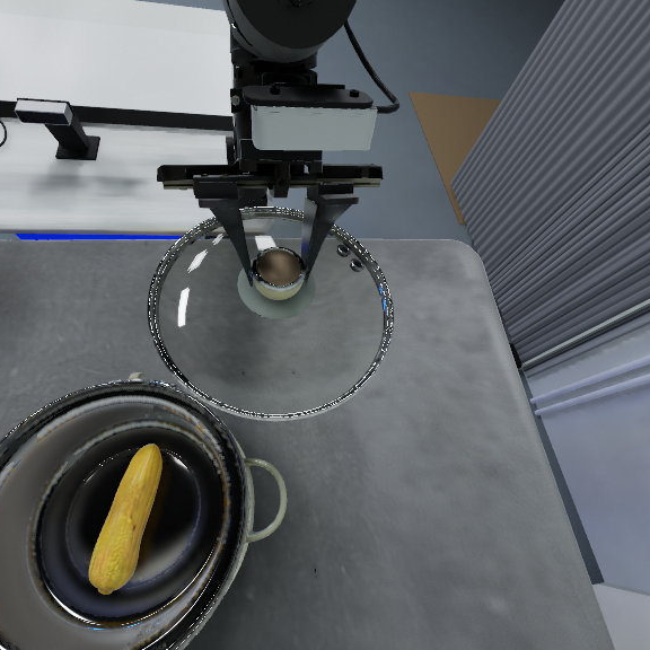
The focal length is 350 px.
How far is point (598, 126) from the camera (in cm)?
111.8
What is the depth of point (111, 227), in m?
0.59
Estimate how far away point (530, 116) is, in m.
1.37
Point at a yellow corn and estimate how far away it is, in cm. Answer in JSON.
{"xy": [121, 554], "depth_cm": 32.8}
